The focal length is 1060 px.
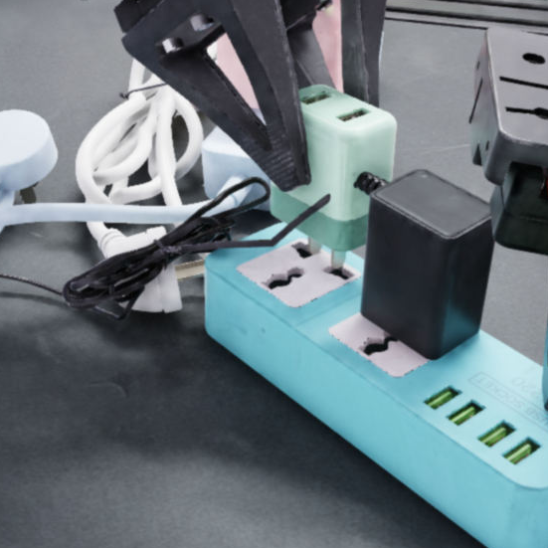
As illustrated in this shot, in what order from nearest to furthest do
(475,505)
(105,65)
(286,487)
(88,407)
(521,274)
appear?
(475,505)
(286,487)
(88,407)
(521,274)
(105,65)

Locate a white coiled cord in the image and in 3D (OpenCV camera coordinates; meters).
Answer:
[167, 186], at (-0.047, -0.039, 0.468)

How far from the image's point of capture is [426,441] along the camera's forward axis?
32.2cm

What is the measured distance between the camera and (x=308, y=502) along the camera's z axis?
0.332 m

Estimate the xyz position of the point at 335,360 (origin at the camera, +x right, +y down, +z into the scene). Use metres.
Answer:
(0.020, 0.028, 0.344)

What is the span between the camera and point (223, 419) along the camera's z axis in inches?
14.37

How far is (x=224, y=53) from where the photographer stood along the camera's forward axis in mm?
494

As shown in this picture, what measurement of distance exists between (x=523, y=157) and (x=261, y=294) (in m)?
0.148

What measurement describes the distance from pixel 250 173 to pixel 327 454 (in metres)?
0.161

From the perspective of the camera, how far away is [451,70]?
62.1 cm

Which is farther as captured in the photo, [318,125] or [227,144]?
[227,144]

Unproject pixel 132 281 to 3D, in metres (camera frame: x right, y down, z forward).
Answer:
(-0.052, 0.003, 0.387)

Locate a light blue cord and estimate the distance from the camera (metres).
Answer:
(151,215), 0.421 metres

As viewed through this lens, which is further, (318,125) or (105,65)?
(105,65)

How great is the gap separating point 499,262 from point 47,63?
31.0 centimetres

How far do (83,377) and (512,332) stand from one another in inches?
6.47

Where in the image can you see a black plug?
(450, 242)

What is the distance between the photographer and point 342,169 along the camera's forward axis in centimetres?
34.8

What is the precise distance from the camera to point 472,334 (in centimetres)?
35.2

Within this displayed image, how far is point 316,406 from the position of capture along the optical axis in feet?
1.189
